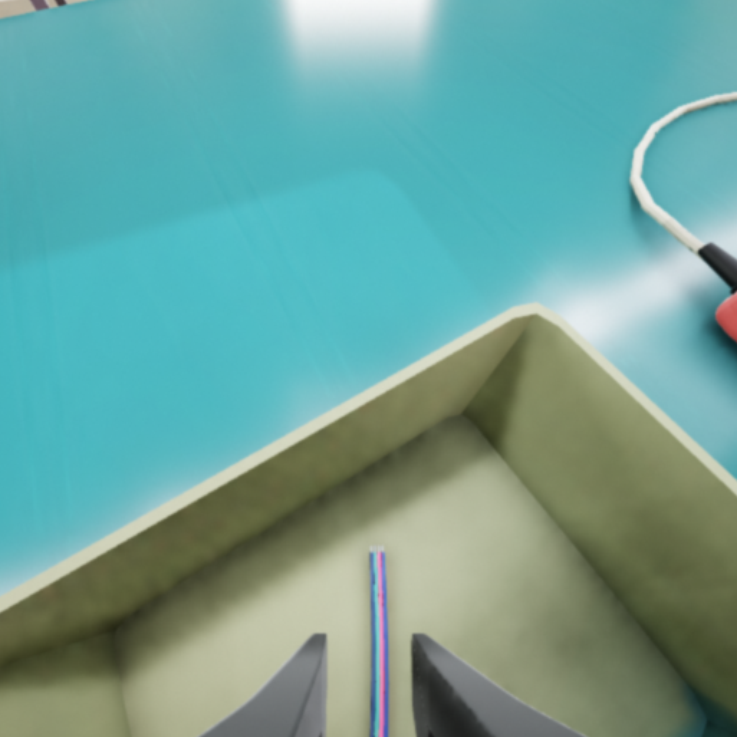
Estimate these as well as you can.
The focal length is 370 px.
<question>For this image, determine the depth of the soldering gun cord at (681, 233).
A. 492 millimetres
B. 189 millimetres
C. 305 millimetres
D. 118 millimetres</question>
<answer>B.</answer>
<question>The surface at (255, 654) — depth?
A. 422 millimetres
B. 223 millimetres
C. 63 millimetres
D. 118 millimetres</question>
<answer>D.</answer>
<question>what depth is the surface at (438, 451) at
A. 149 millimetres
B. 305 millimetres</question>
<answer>A.</answer>
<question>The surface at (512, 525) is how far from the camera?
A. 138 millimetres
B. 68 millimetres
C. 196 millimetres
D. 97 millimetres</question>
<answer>A.</answer>
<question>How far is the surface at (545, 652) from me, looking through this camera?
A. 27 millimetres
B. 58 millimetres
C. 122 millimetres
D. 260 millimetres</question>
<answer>C.</answer>
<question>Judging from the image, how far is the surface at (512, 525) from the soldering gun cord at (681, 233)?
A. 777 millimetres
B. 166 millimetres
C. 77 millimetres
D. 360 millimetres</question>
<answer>B.</answer>
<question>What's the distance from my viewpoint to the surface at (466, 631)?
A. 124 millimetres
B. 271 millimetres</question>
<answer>A.</answer>
